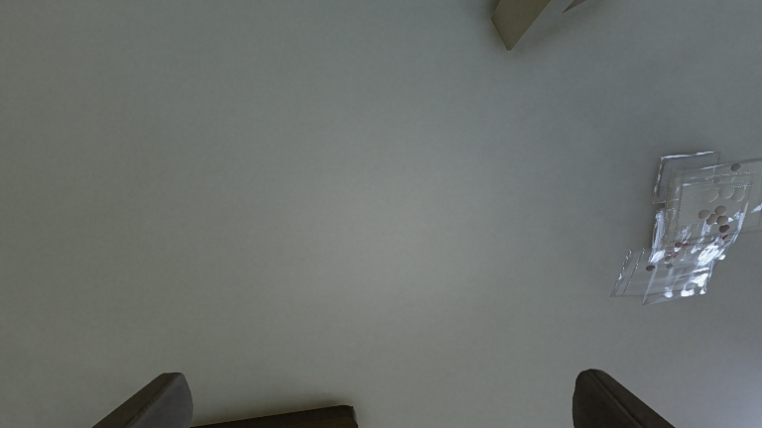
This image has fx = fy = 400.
to get to the surface at [213, 426], which way does the gripper go and how far on each axis
Reply in plain English.
Roughly 108mm left, 165mm down and 94mm forward.
Could you tell me the side and height adjustment to line the gripper up with the surface at [546, 13]? Reply in plain English.
Approximately 70mm right and 73mm up.
Relative move from jaws to the surface at [569, 14]? Reply in plain English.
Roughly 91mm right, 71mm up and 152mm forward.
Please report the left/right offset of the clear packet seen at [720, 195] from the gripper. Reply in plain English.
About 193mm right, I think.
